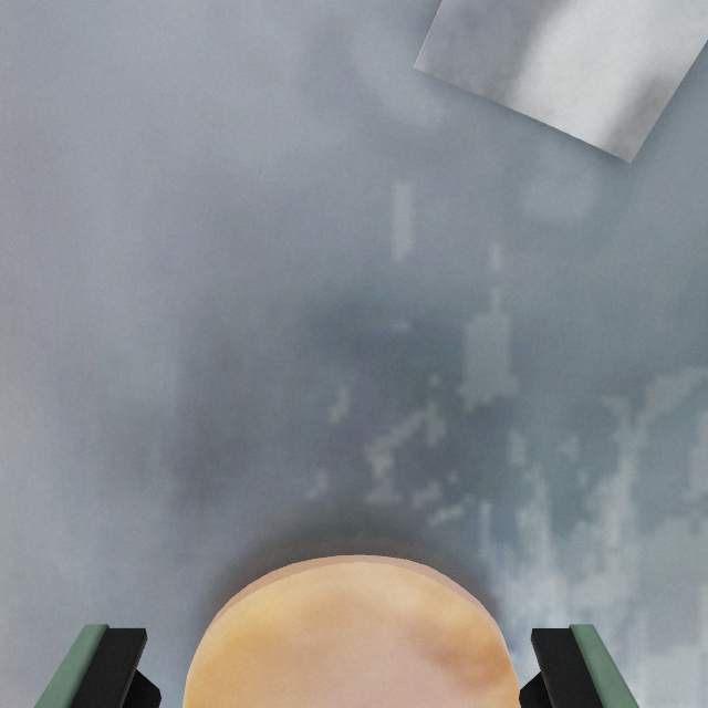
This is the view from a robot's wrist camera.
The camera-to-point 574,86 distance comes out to 8.9 centimetres.
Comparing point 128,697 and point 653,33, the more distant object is point 128,697.
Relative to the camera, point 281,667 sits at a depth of 12.7 centimetres.
